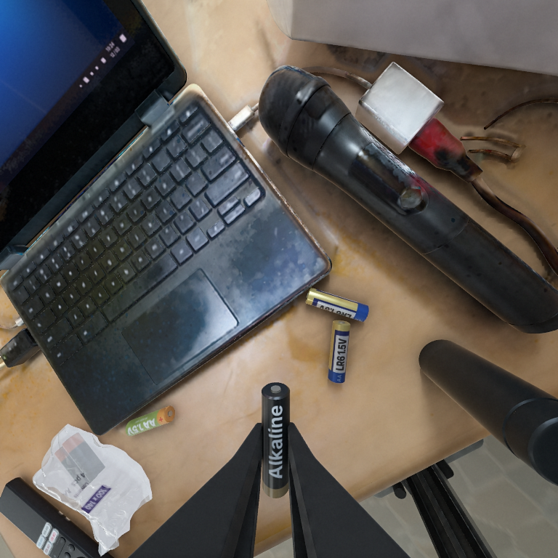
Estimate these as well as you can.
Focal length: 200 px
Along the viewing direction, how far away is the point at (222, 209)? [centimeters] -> approximately 18 cm
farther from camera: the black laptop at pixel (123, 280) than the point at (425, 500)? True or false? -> false
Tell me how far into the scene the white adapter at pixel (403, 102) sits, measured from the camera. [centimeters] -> approximately 15 cm
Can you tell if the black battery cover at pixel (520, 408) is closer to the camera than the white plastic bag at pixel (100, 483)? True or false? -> true
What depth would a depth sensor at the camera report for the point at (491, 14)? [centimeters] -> approximately 12 cm
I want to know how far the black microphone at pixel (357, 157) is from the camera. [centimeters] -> approximately 13 cm
